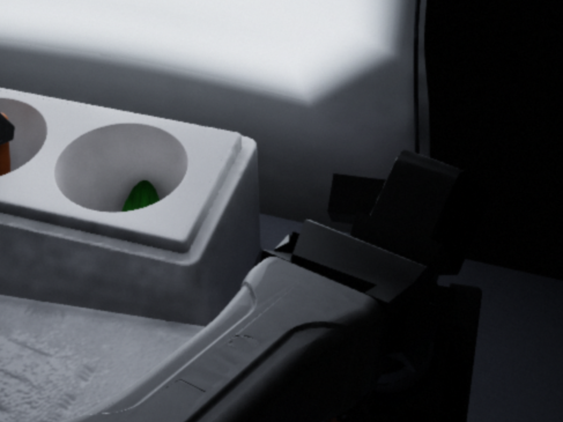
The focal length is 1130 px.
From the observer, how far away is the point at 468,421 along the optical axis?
0.820 metres

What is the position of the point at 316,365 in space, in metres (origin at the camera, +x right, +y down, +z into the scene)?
(0.014, 0.065, 0.481)

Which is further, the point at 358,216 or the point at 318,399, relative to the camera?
the point at 358,216

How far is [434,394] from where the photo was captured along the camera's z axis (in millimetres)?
700

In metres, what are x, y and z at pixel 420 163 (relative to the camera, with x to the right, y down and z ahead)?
(0.074, -0.026, 0.612)

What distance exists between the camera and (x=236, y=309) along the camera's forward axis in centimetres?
49.4

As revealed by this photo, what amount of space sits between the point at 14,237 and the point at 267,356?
15.50 inches

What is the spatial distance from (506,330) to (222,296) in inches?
8.62

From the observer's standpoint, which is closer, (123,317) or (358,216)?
(358,216)

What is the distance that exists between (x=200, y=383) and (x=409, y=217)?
201 mm

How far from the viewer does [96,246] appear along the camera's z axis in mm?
788

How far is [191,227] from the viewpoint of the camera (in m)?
0.783

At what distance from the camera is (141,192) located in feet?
2.947

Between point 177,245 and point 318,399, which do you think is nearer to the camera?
point 318,399

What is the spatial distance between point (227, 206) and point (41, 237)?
13.5 centimetres

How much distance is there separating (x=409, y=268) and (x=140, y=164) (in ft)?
1.285

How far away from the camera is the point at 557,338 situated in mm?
874

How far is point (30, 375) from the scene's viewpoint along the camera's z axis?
0.754 meters

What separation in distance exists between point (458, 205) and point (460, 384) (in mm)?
149

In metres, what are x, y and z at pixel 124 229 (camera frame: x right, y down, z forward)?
(-0.109, 0.013, 0.783)

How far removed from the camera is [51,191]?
811 mm

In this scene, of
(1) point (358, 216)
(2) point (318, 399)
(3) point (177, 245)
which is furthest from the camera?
(3) point (177, 245)

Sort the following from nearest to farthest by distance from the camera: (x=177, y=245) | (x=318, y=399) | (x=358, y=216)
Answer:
(x=318, y=399) < (x=358, y=216) < (x=177, y=245)
